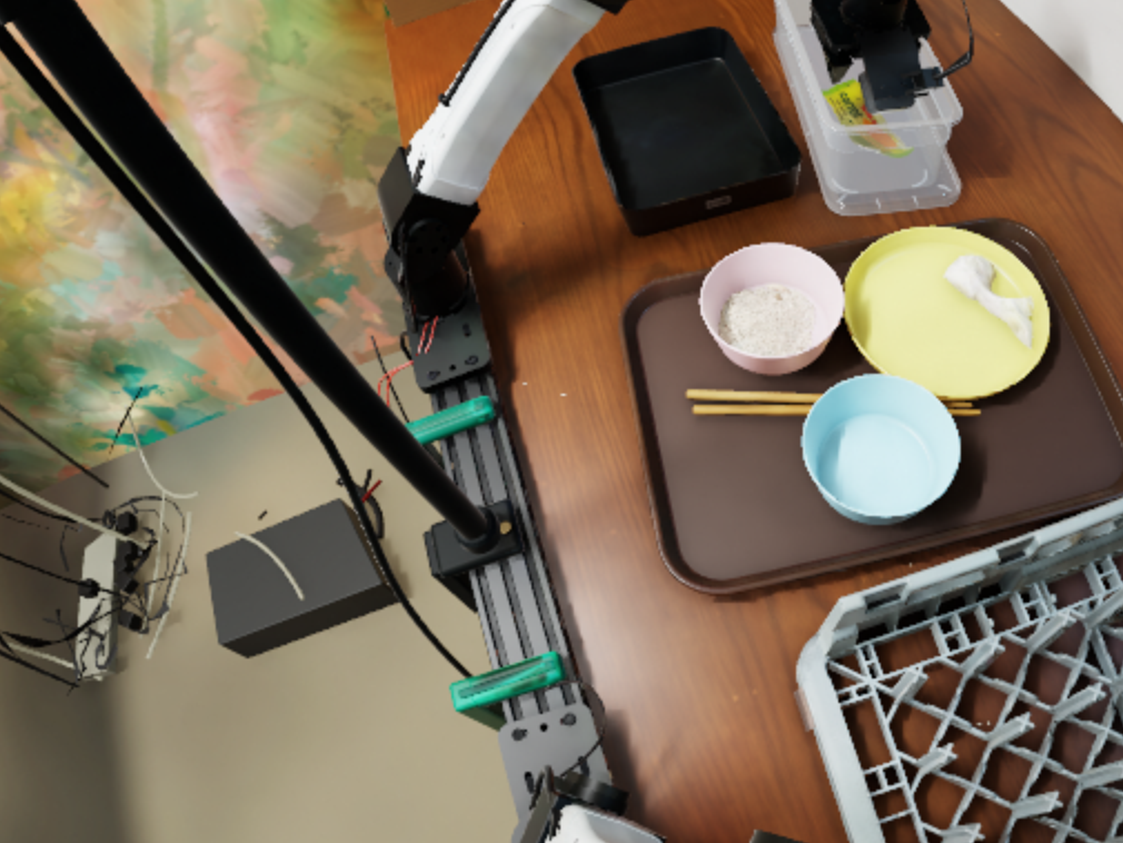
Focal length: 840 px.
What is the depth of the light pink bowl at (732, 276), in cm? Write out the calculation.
Physical size ≈ 11.9 cm
Edges: (701, 309), (842, 309)
Size in the image = 842 − 701 = 141 px
Depth = focal length × physical size ÷ size in the image = 840 × 11.9 ÷ 141 = 70.9 cm
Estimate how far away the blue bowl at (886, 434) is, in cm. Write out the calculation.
Physical size ≈ 11.7 cm
Edges: (814, 480), (949, 412)
Size in the image = √((949 − 814)² + (480 − 412)²) = 151 px
Depth = focal length × physical size ÷ size in the image = 840 × 11.7 ÷ 151 = 65.1 cm
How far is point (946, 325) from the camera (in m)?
0.697
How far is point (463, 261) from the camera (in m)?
0.762
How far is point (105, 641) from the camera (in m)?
1.455
